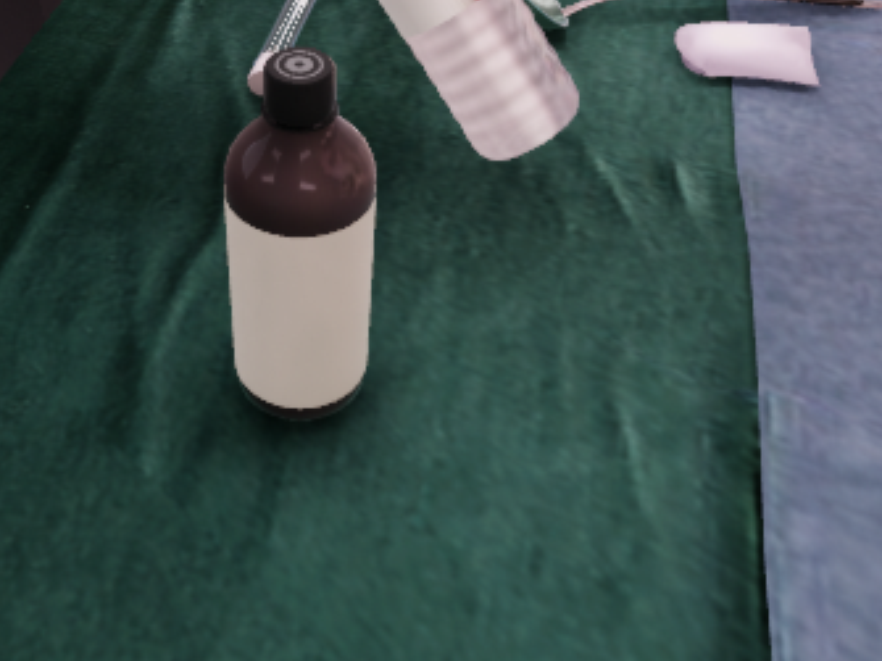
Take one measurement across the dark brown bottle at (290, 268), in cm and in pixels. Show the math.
Real size ≈ 6.2 cm
Edge pixels: (229, 268), (370, 268)
Size in the image = 370 − 229 = 141 px
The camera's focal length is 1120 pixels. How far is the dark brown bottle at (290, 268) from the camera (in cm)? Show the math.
Distance from the camera = focal length × real size ÷ size in the image = 1120 × 6.2 ÷ 141 = 49.2 cm
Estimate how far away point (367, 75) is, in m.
0.759
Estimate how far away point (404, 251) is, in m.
0.631
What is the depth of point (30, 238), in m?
0.642
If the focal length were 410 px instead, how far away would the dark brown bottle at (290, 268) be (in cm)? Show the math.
Distance from the camera = focal length × real size ÷ size in the image = 410 × 6.2 ÷ 141 = 18.0 cm
